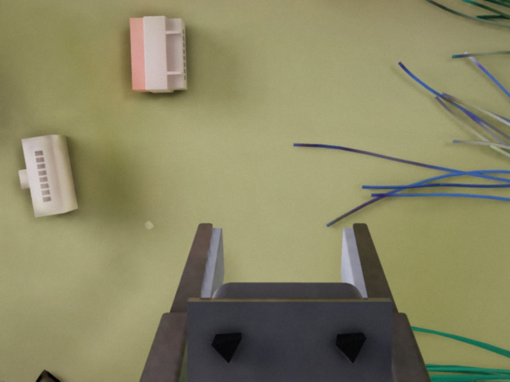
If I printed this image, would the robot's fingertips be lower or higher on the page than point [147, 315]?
Higher.
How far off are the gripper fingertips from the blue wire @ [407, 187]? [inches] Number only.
3.7
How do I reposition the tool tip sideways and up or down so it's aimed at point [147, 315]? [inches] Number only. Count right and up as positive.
[-2.4, -2.9]
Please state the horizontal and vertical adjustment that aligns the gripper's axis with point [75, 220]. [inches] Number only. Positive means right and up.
[-3.7, -1.3]
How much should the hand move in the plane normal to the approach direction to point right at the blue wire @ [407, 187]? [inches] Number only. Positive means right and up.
[2.2, -0.7]
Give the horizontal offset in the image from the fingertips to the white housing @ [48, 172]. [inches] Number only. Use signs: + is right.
-3.9
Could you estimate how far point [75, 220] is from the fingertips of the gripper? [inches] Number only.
4.8
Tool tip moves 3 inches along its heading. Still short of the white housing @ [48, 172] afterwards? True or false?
False.
